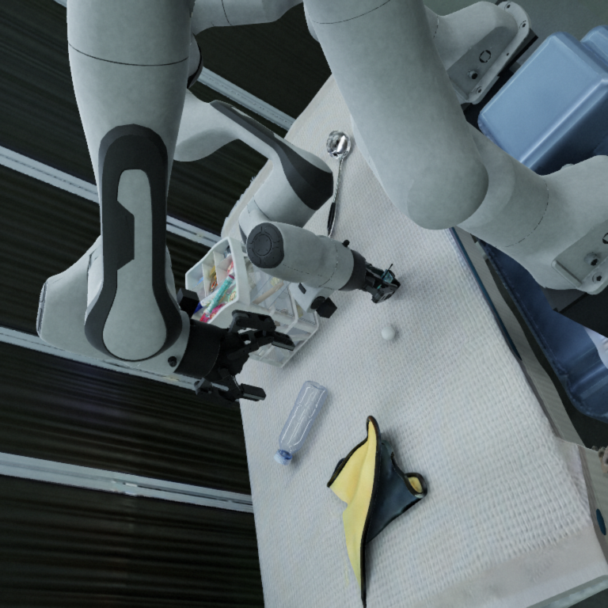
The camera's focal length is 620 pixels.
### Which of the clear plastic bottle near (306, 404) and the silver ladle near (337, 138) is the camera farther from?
the silver ladle

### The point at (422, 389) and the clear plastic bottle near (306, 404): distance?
~28 centimeters

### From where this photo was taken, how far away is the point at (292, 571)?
~120 centimeters

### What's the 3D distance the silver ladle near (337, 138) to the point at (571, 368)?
~77 centimeters

